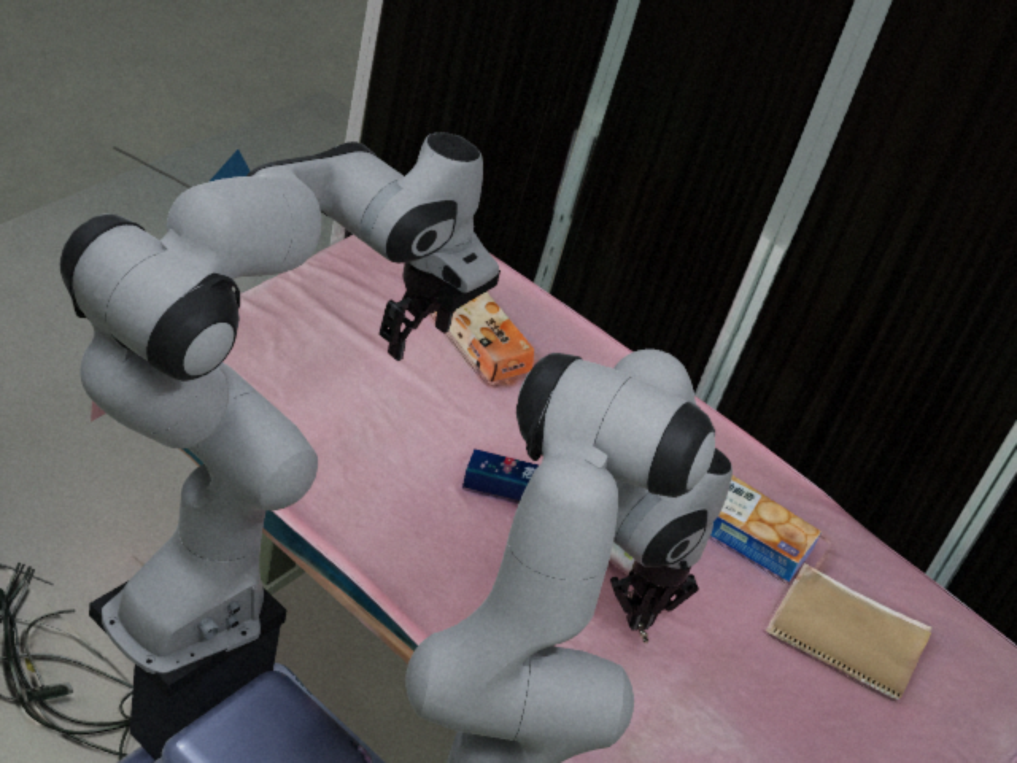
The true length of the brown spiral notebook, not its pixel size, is 0.7 feet.
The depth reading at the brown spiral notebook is 8.0 feet.
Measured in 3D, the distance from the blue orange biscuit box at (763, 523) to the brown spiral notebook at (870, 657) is 0.8 feet.
